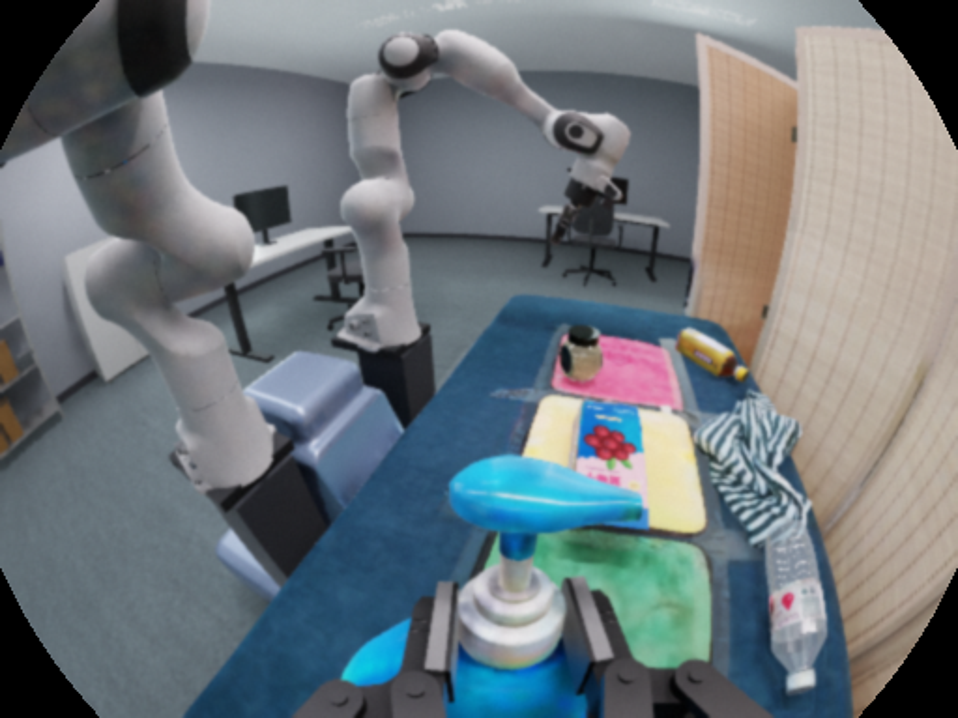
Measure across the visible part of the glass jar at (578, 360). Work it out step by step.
Physical size ≈ 8.7 cm
Edge pixels: (559, 360), (602, 360)
Size in the image = 602 − 559 = 43 px
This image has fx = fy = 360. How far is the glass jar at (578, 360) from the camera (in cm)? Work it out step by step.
Depth = focal length × physical size / size in the image = 360 × 8.7 / 43 = 72.8 cm
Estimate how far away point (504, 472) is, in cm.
8.8
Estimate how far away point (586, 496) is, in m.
0.081
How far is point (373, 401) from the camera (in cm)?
76.9
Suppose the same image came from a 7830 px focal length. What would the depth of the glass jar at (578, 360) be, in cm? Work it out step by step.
Depth = focal length × physical size / size in the image = 7830 × 8.7 / 43 = 1584.2 cm
